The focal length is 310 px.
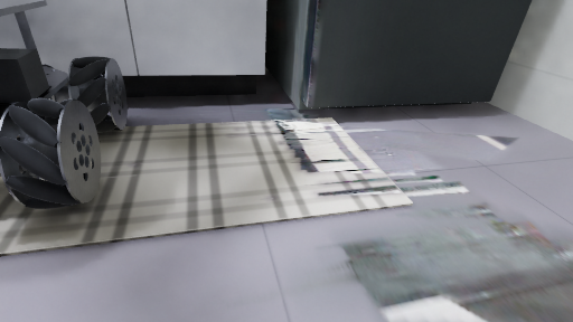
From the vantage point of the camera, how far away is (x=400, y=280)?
47.2cm

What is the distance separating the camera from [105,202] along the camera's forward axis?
1.880 feet

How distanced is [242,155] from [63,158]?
14.54 inches

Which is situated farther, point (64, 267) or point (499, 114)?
point (499, 114)

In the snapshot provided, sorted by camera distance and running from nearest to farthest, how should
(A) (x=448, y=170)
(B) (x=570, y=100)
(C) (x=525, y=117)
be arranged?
(A) (x=448, y=170) < (B) (x=570, y=100) < (C) (x=525, y=117)

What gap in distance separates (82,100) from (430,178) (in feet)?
2.65

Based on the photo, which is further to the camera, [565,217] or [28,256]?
[565,217]

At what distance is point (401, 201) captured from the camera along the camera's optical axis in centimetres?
63.3

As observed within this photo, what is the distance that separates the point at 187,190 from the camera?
621 millimetres

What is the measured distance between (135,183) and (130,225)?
0.13m

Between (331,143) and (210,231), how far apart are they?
0.43 metres

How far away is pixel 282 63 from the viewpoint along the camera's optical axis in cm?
116.8

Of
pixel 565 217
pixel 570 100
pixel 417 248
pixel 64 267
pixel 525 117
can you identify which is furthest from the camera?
pixel 525 117

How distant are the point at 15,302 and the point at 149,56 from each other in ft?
2.34

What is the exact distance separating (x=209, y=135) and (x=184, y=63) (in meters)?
0.28

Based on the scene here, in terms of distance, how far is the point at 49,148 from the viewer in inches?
19.41

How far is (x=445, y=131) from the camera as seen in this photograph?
38.63 inches

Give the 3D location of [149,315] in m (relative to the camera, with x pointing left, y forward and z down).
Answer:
(0.175, 0.398, 0.198)

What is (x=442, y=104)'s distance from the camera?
1.15 meters

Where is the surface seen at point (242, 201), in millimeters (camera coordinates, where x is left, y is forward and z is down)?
(85, 601, 79)

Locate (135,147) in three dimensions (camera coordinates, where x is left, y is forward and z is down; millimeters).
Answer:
(367, 759, -34)

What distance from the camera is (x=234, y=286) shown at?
44.4 centimetres

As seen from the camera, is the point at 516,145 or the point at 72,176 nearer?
the point at 72,176
